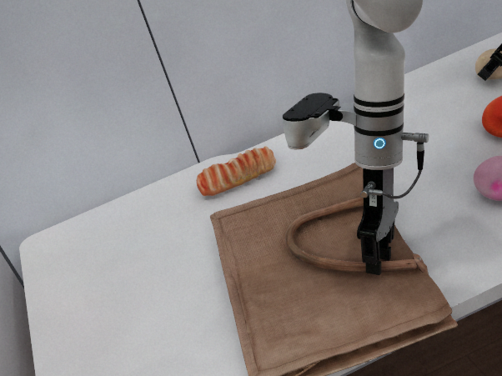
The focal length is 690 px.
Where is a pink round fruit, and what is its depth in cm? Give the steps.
Location: (496, 173)
Endpoints: (496, 156), (496, 200)
Apparent size = 200 - 156 = 44 px
Physical size ~ 6.4 cm
Depth = focal length * physical size / apparent size = 690 * 6.4 / 44 = 100.4 cm
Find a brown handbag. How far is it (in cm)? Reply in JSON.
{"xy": [321, 295], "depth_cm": 91.0}
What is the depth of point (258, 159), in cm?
119.9
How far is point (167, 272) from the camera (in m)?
1.07
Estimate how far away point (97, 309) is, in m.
1.05
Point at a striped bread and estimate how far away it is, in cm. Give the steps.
Location: (228, 173)
Endpoints: (197, 187), (273, 155)
Apparent size = sqrt((273 - 197)**2 + (187 - 155)**2) = 82 px
Physical size ~ 14.4 cm
Depth = focal length * physical size / apparent size = 690 * 14.4 / 82 = 121.2 cm
